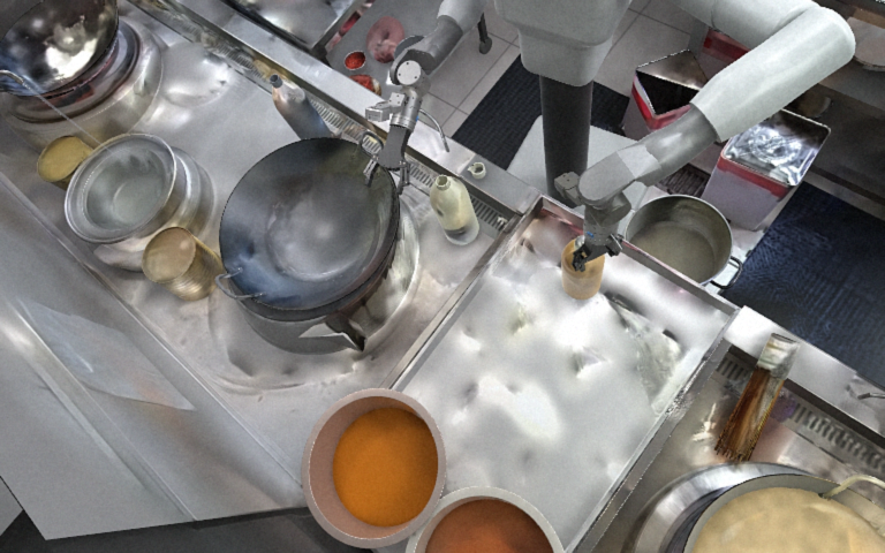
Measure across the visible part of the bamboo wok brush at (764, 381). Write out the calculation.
True size ~ 27.0 cm
Opposite edges: (729, 459), (785, 337)
Size in the image = sqrt((785 - 729)**2 + (459 - 337)**2) = 134 px
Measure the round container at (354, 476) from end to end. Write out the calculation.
True size ~ 30.0 cm
Opposite edges: (373, 388), (373, 548)
Size in the image = 548 - 388 = 160 px
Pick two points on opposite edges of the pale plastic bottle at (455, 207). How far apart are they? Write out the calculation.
True size ~ 9.0 cm
Opposite edges: (436, 217), (471, 201)
Size in the image = sqrt((471 - 436)**2 + (217 - 201)**2) = 38 px
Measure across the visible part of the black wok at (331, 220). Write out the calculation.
True size ~ 45.9 cm
Opposite edges: (219, 235), (399, 212)
Size in the image = sqrt((399 - 219)**2 + (235 - 212)**2) = 181 px
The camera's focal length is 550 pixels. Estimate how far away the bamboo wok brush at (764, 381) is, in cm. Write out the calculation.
Distance = focal length * true size / size in the image = 550 * 27.0 / 134 = 110.8 cm
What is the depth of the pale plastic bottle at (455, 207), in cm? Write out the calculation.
Distance = focal length * true size / size in the image = 550 * 9.0 / 38 = 130.3 cm
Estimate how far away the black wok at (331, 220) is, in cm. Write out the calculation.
Distance = focal length * true size / size in the image = 550 * 45.9 / 181 = 139.5 cm
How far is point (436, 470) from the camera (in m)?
1.17
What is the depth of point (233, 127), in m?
1.75
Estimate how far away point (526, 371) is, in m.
1.31
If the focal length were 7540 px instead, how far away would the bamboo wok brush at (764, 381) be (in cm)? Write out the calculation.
Distance = focal length * true size / size in the image = 7540 * 27.0 / 134 = 1519.3 cm
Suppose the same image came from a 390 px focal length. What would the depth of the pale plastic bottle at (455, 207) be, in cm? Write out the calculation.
Distance = focal length * true size / size in the image = 390 * 9.0 / 38 = 92.4 cm
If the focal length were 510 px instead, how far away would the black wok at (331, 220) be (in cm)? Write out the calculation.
Distance = focal length * true size / size in the image = 510 * 45.9 / 181 = 129.3 cm
